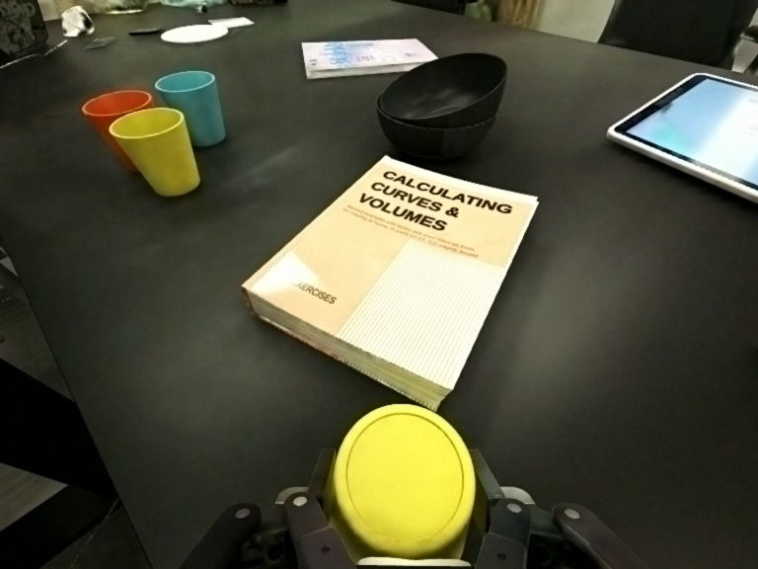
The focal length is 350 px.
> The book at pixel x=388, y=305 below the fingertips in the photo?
No
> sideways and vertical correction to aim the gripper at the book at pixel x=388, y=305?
Left 0.3 cm; up 6.9 cm
